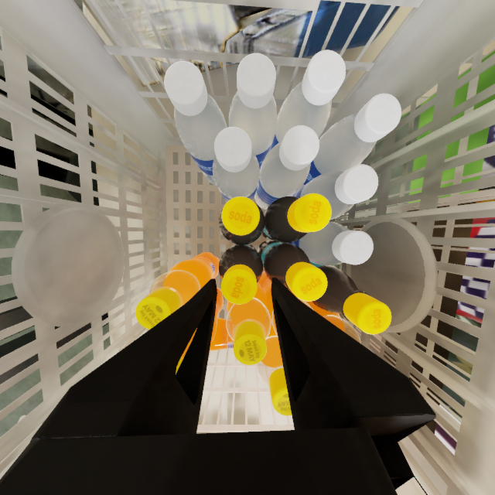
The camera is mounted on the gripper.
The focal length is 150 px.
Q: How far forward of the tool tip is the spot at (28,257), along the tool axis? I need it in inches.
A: 0.3 inches
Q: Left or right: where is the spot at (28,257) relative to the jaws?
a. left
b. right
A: a. left
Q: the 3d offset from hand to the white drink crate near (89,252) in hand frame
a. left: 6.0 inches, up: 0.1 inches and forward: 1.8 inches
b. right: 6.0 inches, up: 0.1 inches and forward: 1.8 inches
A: a. left: 6.0 inches, up: 0.1 inches and forward: 1.8 inches
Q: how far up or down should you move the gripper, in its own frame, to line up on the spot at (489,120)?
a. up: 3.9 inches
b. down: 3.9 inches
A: a. up: 3.9 inches
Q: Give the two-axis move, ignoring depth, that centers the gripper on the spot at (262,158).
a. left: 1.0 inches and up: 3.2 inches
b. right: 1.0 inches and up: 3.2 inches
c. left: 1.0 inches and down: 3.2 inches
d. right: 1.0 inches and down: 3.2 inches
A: b. right: 1.0 inches and up: 3.2 inches
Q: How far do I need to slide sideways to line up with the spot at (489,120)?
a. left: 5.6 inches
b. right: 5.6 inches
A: b. right: 5.6 inches
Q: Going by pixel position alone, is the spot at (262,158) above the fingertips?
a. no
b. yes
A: b. yes
